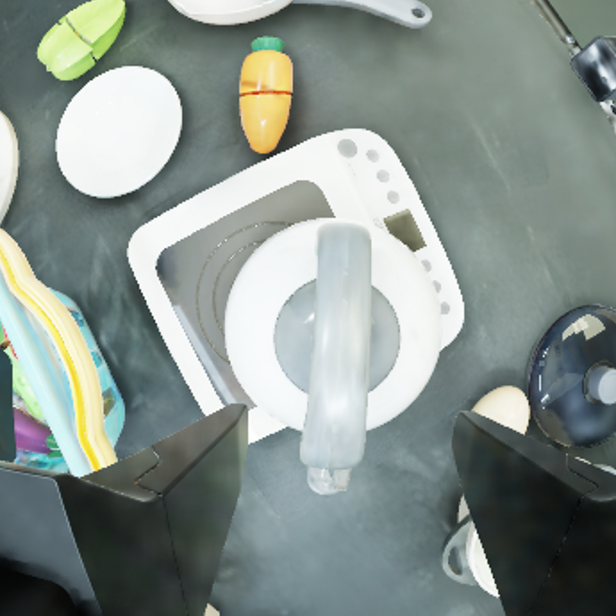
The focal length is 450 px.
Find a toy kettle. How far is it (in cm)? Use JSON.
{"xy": [340, 293], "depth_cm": 15.2}
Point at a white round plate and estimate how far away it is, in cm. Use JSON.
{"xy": [140, 133], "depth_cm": 27.8}
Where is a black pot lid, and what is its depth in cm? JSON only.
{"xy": [570, 377], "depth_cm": 29.9}
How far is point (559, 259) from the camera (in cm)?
30.2
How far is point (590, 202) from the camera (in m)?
0.30
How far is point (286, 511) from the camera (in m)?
0.32
